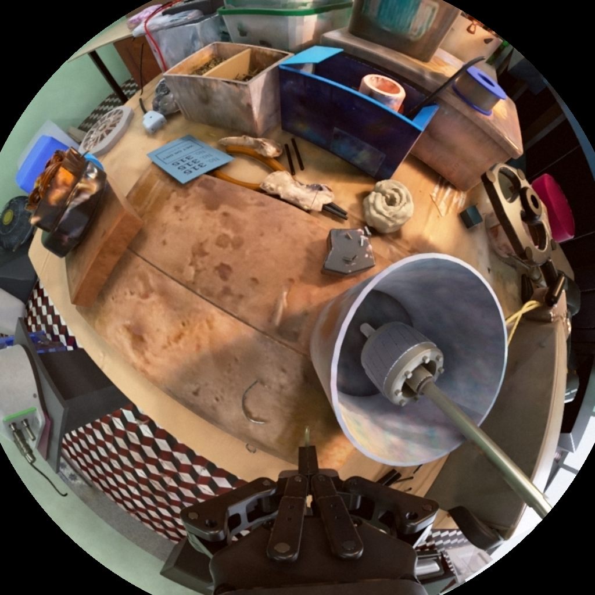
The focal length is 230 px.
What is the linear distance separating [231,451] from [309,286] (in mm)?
189

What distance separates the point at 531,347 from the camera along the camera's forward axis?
102 mm

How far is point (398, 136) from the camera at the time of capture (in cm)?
15.2

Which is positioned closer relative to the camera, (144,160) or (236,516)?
(236,516)

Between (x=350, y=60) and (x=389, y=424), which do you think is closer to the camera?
(x=389, y=424)

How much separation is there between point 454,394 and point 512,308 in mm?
235

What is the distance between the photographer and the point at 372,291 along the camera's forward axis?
18.4 centimetres

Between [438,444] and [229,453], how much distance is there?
0.20 metres

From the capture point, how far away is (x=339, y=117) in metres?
0.17

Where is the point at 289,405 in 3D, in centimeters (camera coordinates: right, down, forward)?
(-0.7, 9.1, 17.8)

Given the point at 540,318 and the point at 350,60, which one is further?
the point at 350,60

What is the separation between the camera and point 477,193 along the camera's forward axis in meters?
0.23

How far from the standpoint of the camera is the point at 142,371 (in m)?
0.18

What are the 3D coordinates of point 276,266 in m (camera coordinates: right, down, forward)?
(-0.018, -0.025, 0.189)

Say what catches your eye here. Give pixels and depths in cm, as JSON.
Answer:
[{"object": "brown wooden block", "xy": [85, 258], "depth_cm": 15.0}, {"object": "copper stator", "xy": [75, 186], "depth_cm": 12.0}, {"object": "dark blue box", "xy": [344, 131], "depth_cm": 18.4}, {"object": "silver metal rotor", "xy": [387, 356], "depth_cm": 11.9}]

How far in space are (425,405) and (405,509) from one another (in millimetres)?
73

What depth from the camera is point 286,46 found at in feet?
0.51

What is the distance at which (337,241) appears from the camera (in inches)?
6.73
